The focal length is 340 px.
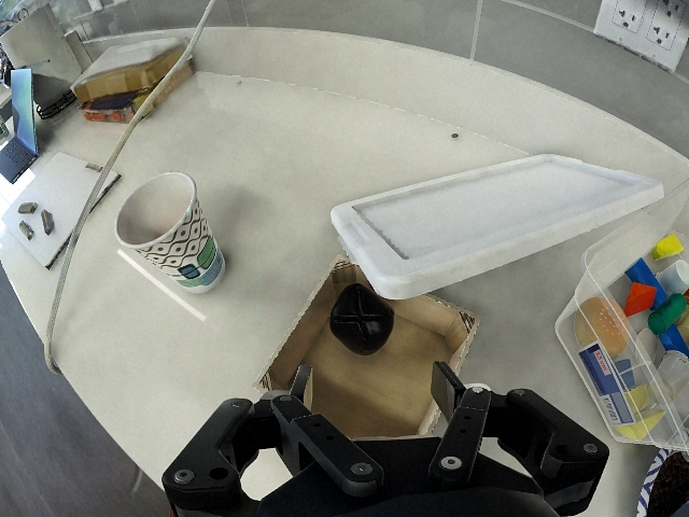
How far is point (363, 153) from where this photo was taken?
0.452 meters

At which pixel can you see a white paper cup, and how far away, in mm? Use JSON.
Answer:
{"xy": [160, 203], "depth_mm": 315}

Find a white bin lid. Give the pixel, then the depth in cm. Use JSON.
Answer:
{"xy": [546, 211], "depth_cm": 25.7}

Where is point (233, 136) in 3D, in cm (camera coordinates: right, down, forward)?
(-17.7, -19.4, 50.0)

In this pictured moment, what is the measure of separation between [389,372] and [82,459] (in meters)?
1.500

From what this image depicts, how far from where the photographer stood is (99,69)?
564 millimetres

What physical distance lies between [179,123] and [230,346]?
1.461ft

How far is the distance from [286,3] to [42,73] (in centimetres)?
78.4

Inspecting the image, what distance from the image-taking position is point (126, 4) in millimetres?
577

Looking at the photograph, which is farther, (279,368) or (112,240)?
(112,240)

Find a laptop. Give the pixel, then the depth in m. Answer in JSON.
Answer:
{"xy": [14, 164], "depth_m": 0.571}

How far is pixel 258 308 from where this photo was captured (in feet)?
1.117

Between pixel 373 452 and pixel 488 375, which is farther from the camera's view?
pixel 488 375

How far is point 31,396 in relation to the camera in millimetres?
1082

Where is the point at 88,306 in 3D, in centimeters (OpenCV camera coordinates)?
(-33.1, 6.2, 35.4)

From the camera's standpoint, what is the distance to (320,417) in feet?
0.358

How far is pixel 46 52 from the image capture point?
56.7 centimetres

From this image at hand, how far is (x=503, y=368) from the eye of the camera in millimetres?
288

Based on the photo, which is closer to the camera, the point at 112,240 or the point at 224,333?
the point at 224,333

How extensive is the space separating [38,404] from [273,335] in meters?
1.707
